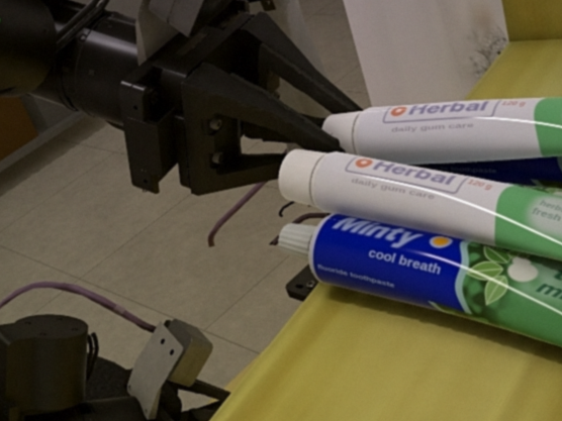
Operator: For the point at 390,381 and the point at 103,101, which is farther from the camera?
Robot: point at 103,101
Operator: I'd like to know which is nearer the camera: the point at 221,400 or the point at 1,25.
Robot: point at 1,25
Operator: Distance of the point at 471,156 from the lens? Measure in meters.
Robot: 0.398
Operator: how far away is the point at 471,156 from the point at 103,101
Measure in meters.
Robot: 0.193
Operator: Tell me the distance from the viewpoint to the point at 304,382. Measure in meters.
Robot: 0.366
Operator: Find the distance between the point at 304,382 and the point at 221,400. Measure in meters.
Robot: 0.472
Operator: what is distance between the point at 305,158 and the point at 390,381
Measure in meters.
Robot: 0.114
